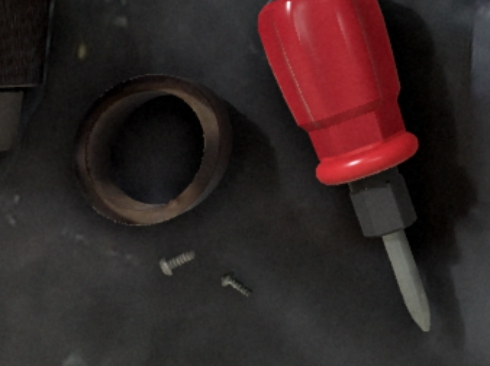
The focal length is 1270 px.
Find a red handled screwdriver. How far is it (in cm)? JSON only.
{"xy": [348, 107], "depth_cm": 31.1}
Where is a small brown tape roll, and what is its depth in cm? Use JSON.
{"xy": [102, 119], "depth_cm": 33.3}
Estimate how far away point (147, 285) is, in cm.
35.6
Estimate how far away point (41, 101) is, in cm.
35.2
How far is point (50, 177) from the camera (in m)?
0.356
